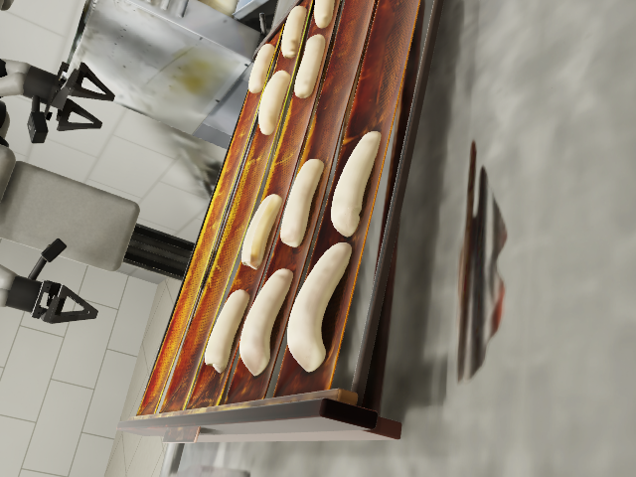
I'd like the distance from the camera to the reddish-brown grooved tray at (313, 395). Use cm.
The camera's distance to the reddish-brown grooved tray at (313, 395) comes out to 45 cm.

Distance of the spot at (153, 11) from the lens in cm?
The distance between the lens and the spot at (153, 11) is 140 cm.

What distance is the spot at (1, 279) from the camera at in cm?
From the lens, the spot at (1, 279) is about 114 cm away.

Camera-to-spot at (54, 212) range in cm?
The distance between the lens and the spot at (54, 212) is 145 cm.

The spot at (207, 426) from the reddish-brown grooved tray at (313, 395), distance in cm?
The actual distance between the spot at (207, 426) and the reddish-brown grooved tray at (313, 395) is close to 18 cm.

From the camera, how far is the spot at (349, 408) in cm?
The camera sees the spot at (349, 408) at a depth of 42 cm.

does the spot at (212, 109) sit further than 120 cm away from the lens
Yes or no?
Yes.

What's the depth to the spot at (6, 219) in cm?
Looking through the camera, the spot at (6, 219) is about 141 cm away.

